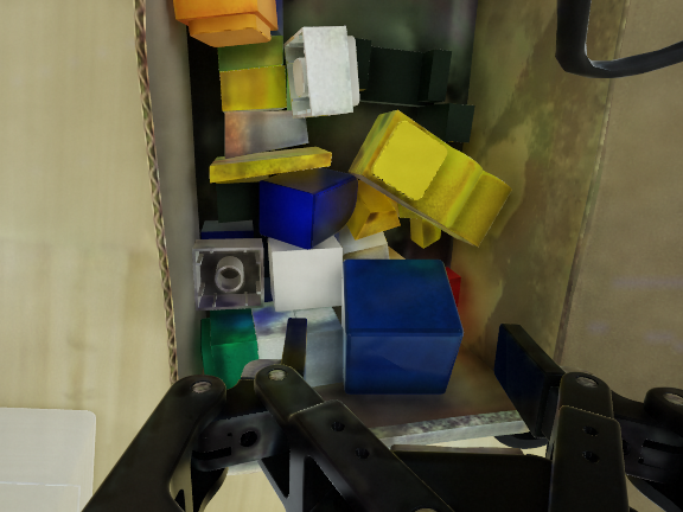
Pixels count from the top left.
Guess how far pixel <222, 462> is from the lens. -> 11.2 cm
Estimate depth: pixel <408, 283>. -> 20.1 cm
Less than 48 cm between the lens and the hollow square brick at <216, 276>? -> yep
